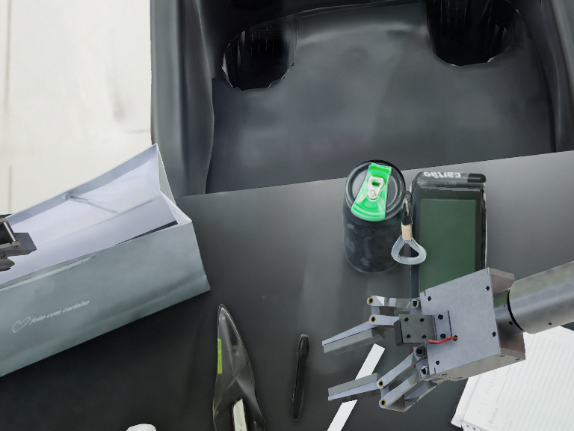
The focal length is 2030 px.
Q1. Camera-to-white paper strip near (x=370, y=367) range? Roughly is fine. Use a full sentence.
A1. The z-distance from the camera to the white paper strip near (x=370, y=367) is 2.3 m.

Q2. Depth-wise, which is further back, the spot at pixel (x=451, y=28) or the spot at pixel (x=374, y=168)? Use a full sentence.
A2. Comparing how far the spot at pixel (x=451, y=28) and the spot at pixel (x=374, y=168) are from the camera, the farther is the spot at pixel (x=451, y=28).

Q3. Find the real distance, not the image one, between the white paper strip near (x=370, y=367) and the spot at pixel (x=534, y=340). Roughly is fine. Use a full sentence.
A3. Between the white paper strip near (x=370, y=367) and the spot at pixel (x=534, y=340), the distance is 0.2 m.

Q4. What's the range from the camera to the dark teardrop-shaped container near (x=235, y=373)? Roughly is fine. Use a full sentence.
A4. The depth of the dark teardrop-shaped container near (x=235, y=373) is 2.3 m.

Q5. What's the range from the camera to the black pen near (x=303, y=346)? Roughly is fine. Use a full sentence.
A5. The z-distance from the camera to the black pen near (x=303, y=346) is 2.3 m.

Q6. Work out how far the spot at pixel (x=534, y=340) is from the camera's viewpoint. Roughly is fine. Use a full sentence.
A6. From the viewpoint of this photo, the spot at pixel (x=534, y=340) is 2.3 m away.

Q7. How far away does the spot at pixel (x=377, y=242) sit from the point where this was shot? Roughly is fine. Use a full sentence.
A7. The z-distance from the camera to the spot at pixel (x=377, y=242) is 2.2 m.

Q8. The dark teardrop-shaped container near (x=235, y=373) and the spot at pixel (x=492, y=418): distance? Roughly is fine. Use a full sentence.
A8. The distance of the dark teardrop-shaped container near (x=235, y=373) from the spot at pixel (x=492, y=418) is about 0.3 m.

